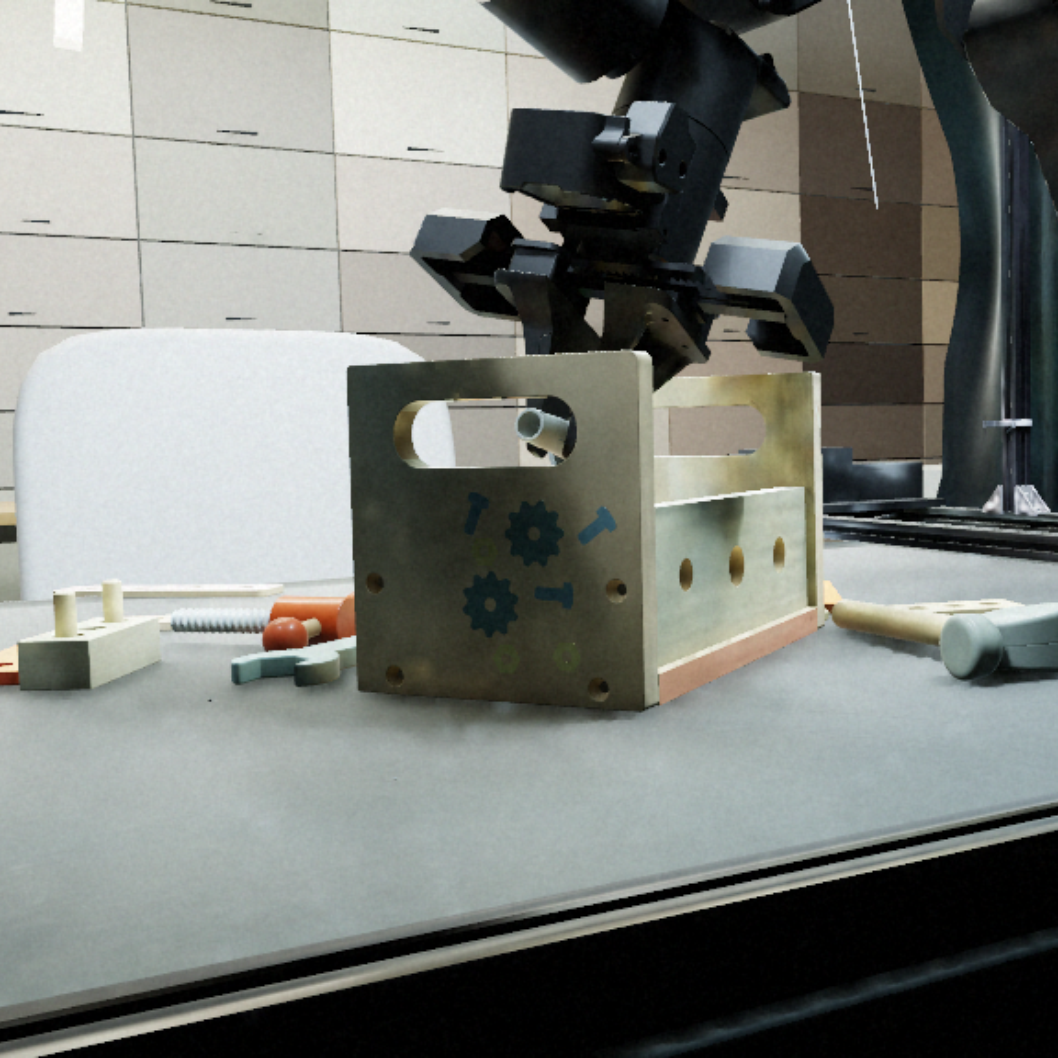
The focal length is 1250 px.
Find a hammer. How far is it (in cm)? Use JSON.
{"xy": [1027, 645], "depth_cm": 48.5}
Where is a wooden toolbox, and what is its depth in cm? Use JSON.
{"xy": [634, 597], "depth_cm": 44.1}
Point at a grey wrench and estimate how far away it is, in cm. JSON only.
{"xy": [326, 669], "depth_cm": 51.0}
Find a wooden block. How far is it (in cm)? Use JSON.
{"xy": [74, 651], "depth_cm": 50.7}
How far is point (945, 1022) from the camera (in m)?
0.23
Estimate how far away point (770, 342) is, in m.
0.54
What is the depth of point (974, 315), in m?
1.43
